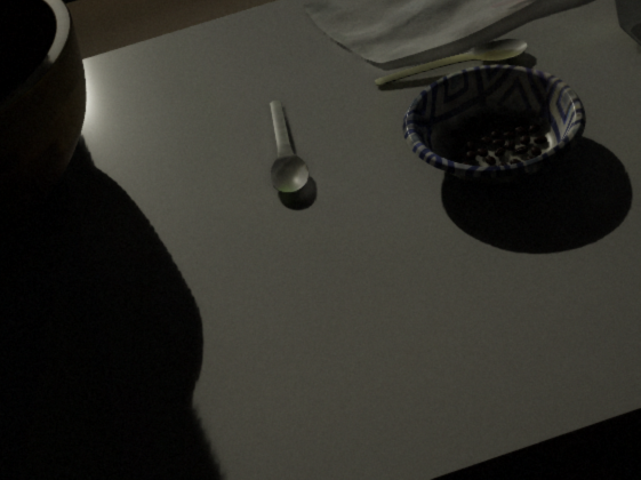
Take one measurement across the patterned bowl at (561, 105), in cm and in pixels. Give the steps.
Physical size ≈ 14.9 cm
Edges: (403, 124), (585, 124)
Size in the image = 585 - 403 = 182 px
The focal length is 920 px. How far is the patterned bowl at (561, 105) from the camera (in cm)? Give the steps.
Distance from the camera = focal length × physical size / size in the image = 920 × 14.9 / 182 = 75.3 cm
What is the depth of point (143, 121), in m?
0.948
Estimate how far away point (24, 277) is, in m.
0.803
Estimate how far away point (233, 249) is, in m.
0.777
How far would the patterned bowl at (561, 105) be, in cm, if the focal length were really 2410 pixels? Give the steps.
Distance from the camera = focal length × physical size / size in the image = 2410 × 14.9 / 182 = 197.3 cm
